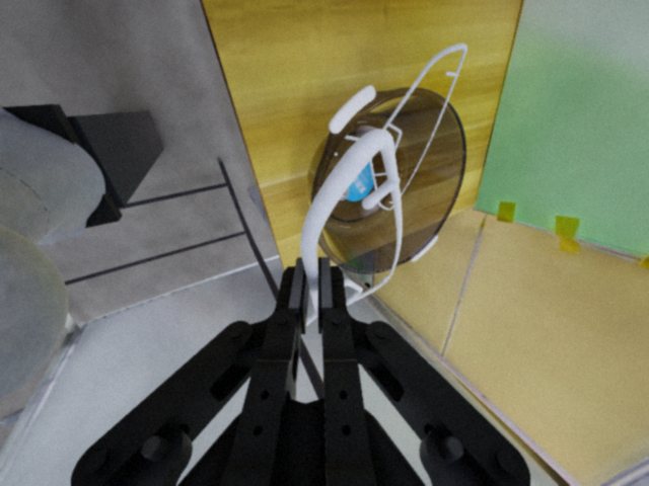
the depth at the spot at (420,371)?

It's roughly 8.5 centimeters from the lens.

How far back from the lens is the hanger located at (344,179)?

6.7 centimeters, roughly.

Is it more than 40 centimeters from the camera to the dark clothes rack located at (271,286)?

yes

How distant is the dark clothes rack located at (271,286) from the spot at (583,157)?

85.8 centimeters

